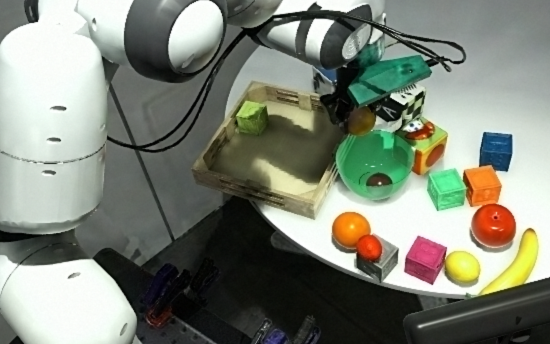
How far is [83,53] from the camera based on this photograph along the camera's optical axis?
20.36 inches

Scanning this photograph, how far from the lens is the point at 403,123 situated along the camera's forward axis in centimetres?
134.3

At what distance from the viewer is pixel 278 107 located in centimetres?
144.7

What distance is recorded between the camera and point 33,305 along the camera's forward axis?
23.50 inches

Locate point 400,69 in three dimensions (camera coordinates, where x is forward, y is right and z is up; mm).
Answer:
(971, 199, 164)

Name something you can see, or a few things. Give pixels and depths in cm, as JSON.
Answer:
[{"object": "mushroom toy cube", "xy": [421, 142], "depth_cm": 122.0}, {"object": "blue cube", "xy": [495, 148], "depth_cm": 122.6}, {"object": "red toy apple", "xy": [496, 232], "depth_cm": 108.5}, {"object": "orange cube", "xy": [481, 192], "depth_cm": 117.8}, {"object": "light green cube", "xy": [255, 115], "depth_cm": 136.6}, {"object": "green bowl", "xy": [392, 155], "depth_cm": 126.8}]

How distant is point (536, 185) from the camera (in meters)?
1.222

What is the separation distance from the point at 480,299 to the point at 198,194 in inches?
64.33

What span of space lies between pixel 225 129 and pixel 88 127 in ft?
2.707

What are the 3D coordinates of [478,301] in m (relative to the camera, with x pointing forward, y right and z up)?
(0.510, 0.166, -0.106)

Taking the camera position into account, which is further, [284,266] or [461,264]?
[284,266]

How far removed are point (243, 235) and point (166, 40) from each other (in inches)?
65.33

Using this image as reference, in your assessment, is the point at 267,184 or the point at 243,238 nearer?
the point at 267,184

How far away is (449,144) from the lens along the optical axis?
4.319 feet

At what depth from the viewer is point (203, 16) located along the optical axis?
20.30 inches

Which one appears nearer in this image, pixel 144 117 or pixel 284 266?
pixel 144 117

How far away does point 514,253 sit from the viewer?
1128 millimetres

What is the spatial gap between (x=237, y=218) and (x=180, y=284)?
112.8 centimetres
